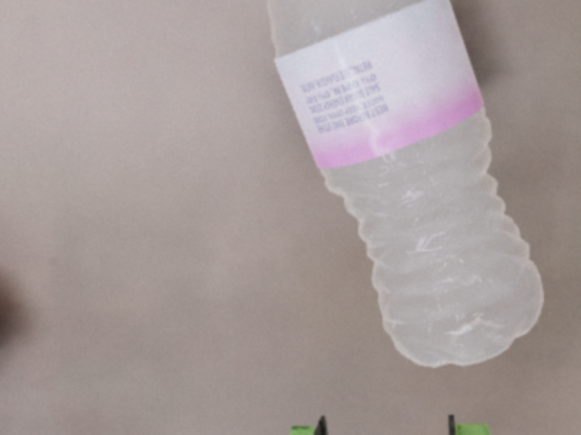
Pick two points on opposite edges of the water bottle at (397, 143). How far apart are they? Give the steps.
Physical size ≈ 5.3 cm
Edge pixels: (319, 170), (485, 115)
Apparent size = √((485 − 319)² + (170 − 115)²) = 175 px
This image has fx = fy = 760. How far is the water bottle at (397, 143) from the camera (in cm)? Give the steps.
Depth = focal length × physical size ÷ apparent size = 760 × 5.3 ÷ 175 = 23.0 cm
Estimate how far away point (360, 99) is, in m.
0.212
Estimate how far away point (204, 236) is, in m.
0.287
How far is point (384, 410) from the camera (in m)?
0.315
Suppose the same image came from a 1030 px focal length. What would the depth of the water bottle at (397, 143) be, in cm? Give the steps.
Depth = focal length × physical size ÷ apparent size = 1030 × 5.3 ÷ 175 = 31.2 cm
